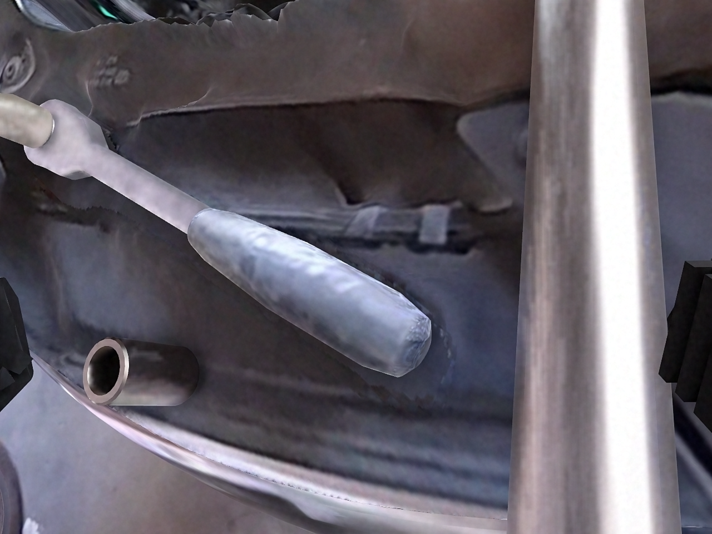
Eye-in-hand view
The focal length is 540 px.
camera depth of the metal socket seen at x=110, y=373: 21.5 cm
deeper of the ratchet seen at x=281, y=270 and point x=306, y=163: point x=306, y=163
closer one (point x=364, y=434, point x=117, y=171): point x=364, y=434
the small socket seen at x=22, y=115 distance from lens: 26.7 cm
